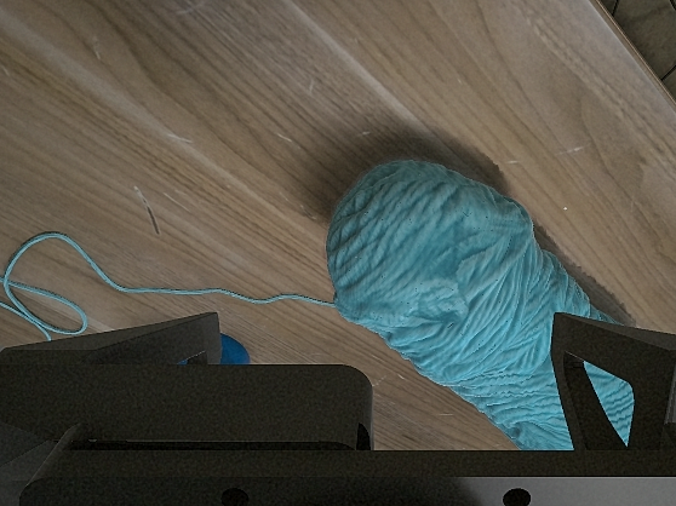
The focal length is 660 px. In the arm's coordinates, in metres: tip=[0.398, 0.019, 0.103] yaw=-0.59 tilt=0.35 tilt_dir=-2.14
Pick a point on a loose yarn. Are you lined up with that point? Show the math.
Loose yarn: pixel (4, 280)
Where the gripper would land: (387, 46)
Gap right in the picture ~ -0.259 m
Gap up in the picture ~ -0.163 m
Picture right, in the arm's axes = (cos(yaw), sin(yaw)) = (cos(-0.59), sin(-0.59)) = (0.831, -0.556)
Picture up, in the arm's axes = (-sin(yaw), cos(yaw)) = (0.556, 0.831)
Move = gap right * picture right + gap up * picture up = -0.259 * (0.831, -0.556) + (-0.163) * (0.556, 0.831) = (-0.306, 0.009) m
Target = tip + move = (0.398, 0.019) + (-0.306, 0.009) = (0.092, 0.028) m
Distance to move = sqrt((-0.306)**2 + 0.009**2) = 0.306 m
Lined up (within 0.02 m)? 0.306 >= 0.02, so no
